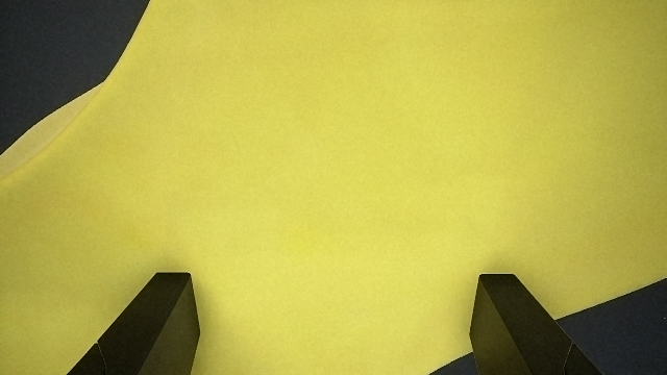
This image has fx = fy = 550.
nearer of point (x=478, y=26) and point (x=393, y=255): point (x=478, y=26)
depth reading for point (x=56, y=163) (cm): 10
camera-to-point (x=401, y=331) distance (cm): 13
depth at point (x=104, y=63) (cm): 29
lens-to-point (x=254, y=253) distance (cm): 12
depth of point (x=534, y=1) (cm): 9
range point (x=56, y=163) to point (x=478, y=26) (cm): 8
